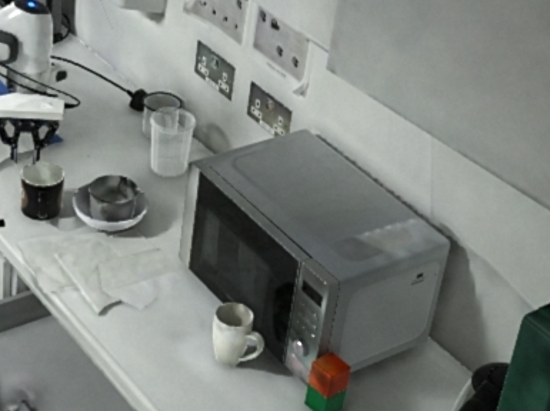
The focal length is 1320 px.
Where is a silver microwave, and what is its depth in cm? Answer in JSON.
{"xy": [340, 294], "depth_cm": 227.9}
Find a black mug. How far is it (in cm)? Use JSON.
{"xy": [46, 193], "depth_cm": 270.9}
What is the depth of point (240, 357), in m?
2.421
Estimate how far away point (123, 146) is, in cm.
304.5
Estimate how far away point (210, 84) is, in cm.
299.5
